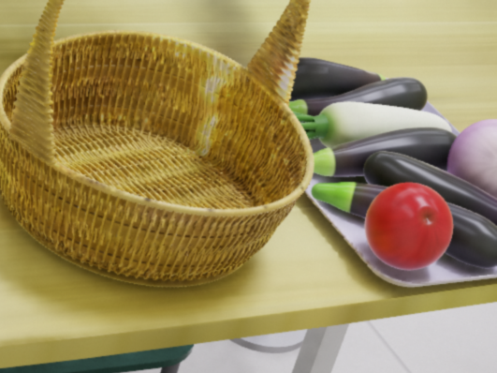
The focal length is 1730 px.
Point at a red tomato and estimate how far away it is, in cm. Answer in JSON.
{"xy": [421, 223], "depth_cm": 134.0}
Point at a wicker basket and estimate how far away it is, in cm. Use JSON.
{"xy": [109, 171], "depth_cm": 138.8}
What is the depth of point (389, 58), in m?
1.72
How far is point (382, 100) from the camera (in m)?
1.56
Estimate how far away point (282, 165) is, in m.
1.37
